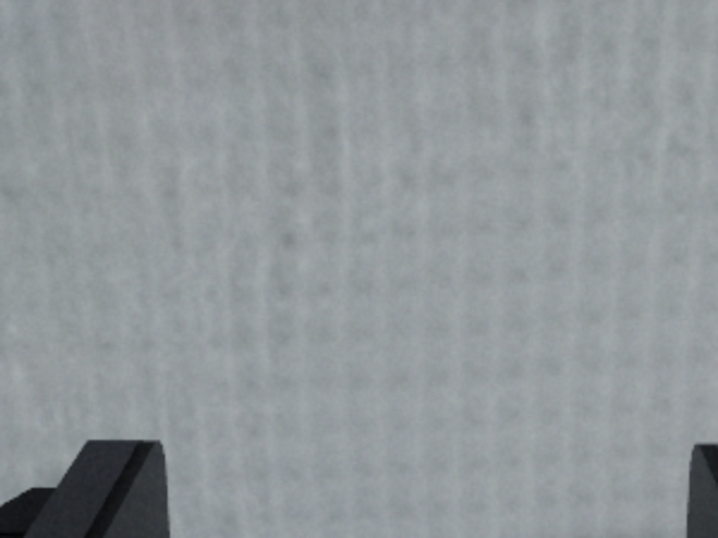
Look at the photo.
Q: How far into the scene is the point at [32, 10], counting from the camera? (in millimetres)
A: 300 mm
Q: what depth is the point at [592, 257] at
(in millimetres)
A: 317 mm
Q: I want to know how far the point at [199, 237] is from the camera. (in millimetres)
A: 320 mm
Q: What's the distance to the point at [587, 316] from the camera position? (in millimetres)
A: 324 mm
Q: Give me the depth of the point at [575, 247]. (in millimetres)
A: 317 mm
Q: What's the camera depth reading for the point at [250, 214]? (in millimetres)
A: 317 mm
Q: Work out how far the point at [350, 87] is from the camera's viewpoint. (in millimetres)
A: 303 mm
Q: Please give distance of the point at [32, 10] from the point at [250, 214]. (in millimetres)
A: 56 mm
